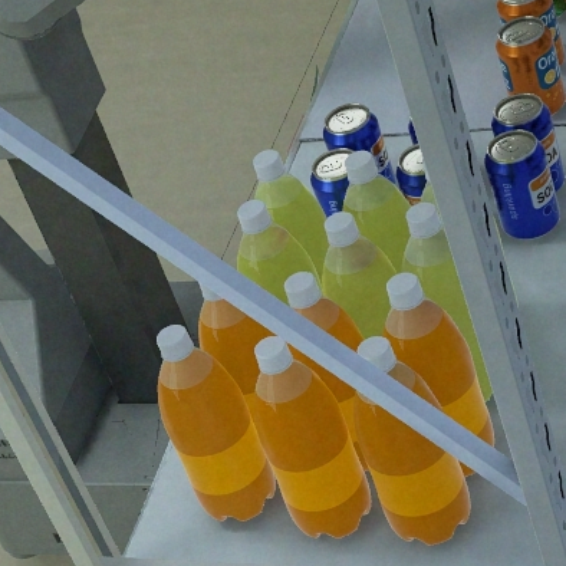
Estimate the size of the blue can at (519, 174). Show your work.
Physical span ≈ 12.3 cm
Edge pixels: (508, 130), (535, 238)
Apparent span = sqrt((535 - 508)^2 + (238 - 130)^2) = 111 px
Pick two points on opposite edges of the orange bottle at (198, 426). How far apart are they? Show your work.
Physical span ≈ 8.4 cm
Edge pixels: (169, 438), (248, 407)
Apparent span = sqrt((248 - 169)^2 + (438 - 407)^2) = 85 px
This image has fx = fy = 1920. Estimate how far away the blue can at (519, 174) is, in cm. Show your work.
Depth = focal length * physical span / apparent span = 1920 * 12.3 / 111 = 212.8 cm
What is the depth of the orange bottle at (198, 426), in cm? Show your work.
Depth = focal length * physical span / apparent span = 1920 * 8.4 / 85 = 189.7 cm
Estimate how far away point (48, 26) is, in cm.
243.5
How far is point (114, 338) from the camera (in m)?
3.196
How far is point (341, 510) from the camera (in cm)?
186.6
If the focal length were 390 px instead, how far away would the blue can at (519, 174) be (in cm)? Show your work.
Depth = focal length * physical span / apparent span = 390 * 12.3 / 111 = 43.2 cm
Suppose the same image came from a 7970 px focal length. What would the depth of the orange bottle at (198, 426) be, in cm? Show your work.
Depth = focal length * physical span / apparent span = 7970 * 8.4 / 85 = 787.6 cm
